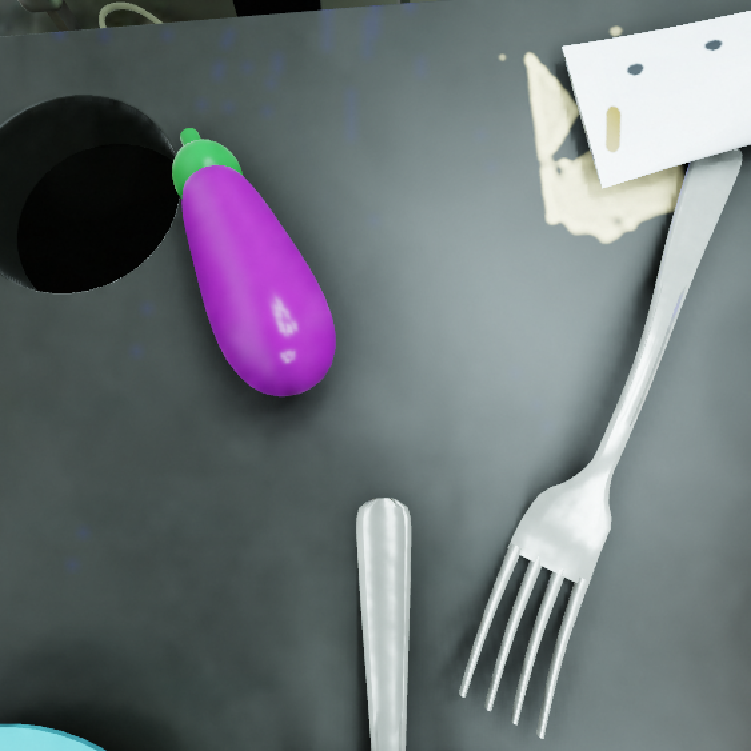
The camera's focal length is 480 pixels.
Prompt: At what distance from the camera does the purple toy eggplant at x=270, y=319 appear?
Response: 0.118 metres

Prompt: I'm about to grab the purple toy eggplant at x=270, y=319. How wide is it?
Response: 0.028 metres

